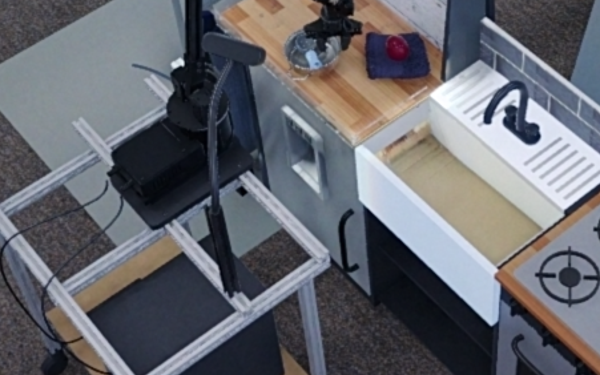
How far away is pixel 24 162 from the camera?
9.385 ft

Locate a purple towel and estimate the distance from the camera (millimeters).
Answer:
(413,65), 2215 millimeters

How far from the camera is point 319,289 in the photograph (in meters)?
2.602

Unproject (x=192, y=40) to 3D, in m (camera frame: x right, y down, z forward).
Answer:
(-0.160, -0.219, 1.950)

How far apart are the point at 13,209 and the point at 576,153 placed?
3.014ft

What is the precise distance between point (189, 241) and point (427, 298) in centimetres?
65.1

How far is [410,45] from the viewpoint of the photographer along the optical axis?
7.356 ft

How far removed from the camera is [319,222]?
8.369 ft

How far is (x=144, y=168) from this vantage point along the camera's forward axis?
2.049 m

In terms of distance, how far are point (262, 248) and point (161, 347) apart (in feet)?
2.153

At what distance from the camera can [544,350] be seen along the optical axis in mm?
2011

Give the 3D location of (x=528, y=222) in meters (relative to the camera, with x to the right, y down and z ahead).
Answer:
(0.375, 0.058, 2.128)

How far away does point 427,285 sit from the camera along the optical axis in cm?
235.2

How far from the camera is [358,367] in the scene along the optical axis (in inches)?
98.07
